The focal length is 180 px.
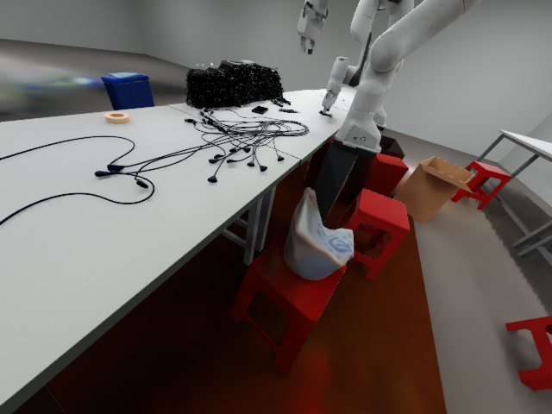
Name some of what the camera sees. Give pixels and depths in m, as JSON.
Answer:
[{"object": "red stool", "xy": [299, 301], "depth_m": 0.551}, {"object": "white sack", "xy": [309, 236], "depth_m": 0.543}]

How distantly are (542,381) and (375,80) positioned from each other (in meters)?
1.591

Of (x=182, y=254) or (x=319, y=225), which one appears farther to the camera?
(x=319, y=225)

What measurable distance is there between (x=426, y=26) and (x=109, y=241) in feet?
3.334

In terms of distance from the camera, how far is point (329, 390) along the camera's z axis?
0.749 metres

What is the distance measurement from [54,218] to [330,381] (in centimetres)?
106.0

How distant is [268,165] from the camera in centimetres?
58.4

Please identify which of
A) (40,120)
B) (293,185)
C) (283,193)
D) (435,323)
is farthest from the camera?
(293,185)

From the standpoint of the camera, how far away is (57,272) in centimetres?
24.7

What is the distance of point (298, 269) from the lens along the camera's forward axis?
586 mm

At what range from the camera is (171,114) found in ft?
2.544

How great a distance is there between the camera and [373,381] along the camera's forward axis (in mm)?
795

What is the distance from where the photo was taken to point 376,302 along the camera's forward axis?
107.7 centimetres

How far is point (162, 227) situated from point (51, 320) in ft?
0.537

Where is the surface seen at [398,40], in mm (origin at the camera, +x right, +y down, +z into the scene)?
(389, -532, 572)

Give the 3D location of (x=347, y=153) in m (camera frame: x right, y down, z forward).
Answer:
(0.342, -0.259, 0.862)

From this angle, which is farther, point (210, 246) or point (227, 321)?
point (210, 246)

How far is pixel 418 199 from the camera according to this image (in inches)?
68.90
